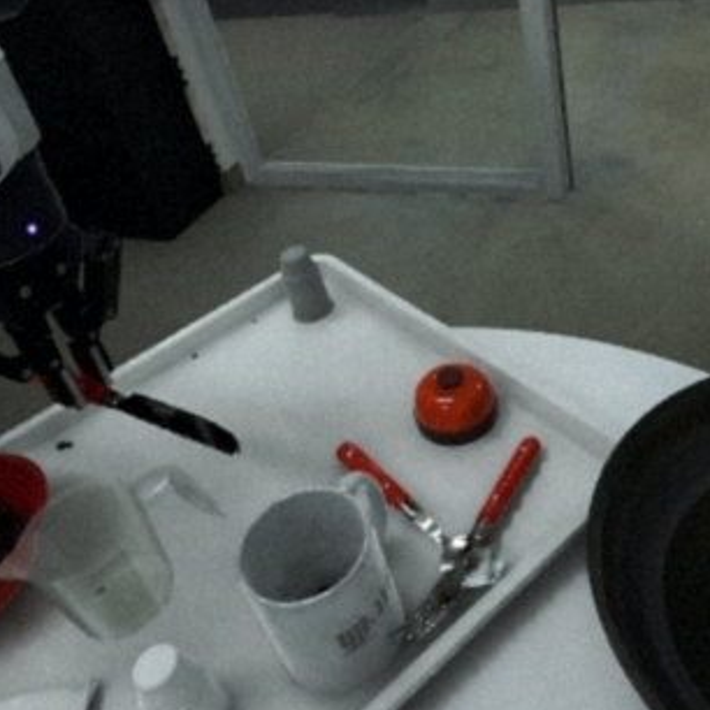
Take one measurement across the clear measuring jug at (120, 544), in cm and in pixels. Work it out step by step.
Real span ≈ 10.2 cm
Edges: (53, 497), (173, 582)
Span in pixels = √((173 - 53)² + (582 - 497)²) = 147 px
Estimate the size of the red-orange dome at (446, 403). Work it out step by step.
Real span ≈ 6.9 cm
Edges: (413, 403), (498, 403)
Span in pixels = 498 - 413 = 85 px
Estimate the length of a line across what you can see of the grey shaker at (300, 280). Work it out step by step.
Real span ≈ 7.8 cm
Edges: (286, 250), (318, 319)
Span in pixels = √((318 - 286)² + (319 - 250)²) = 76 px
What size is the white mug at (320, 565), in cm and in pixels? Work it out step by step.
Real span ≈ 12.3 cm
Edges: (296, 491), (361, 686)
Span in pixels = √((361 - 296)² + (686 - 491)²) = 206 px
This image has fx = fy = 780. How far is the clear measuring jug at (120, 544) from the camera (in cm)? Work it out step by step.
Distance from the camera = focal length · real span / span in pixels = 780 · 10.2 / 147 = 54.1 cm
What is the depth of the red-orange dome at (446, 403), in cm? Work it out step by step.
Distance from the camera = focal length · real span / span in pixels = 780 · 6.9 / 85 = 63.3 cm
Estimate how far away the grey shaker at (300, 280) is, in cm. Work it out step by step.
Distance from the camera = focal length · real span / span in pixels = 780 · 7.8 / 76 = 80.1 cm
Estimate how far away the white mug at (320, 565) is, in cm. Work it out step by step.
Distance from the camera = focal length · real span / span in pixels = 780 · 12.3 / 206 = 46.6 cm
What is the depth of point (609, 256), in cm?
202.2
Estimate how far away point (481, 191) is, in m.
2.385
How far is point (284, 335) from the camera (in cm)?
78.4
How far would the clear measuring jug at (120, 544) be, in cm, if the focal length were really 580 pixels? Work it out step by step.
Distance from the camera = focal length · real span / span in pixels = 580 · 10.2 / 147 = 40.2 cm
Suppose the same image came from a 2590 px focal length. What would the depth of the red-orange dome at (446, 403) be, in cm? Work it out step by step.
Distance from the camera = focal length · real span / span in pixels = 2590 · 6.9 / 85 = 210.2 cm
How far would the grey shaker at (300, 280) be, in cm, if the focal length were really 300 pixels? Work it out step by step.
Distance from the camera = focal length · real span / span in pixels = 300 · 7.8 / 76 = 30.8 cm
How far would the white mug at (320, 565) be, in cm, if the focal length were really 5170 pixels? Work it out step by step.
Distance from the camera = focal length · real span / span in pixels = 5170 · 12.3 / 206 = 308.7 cm
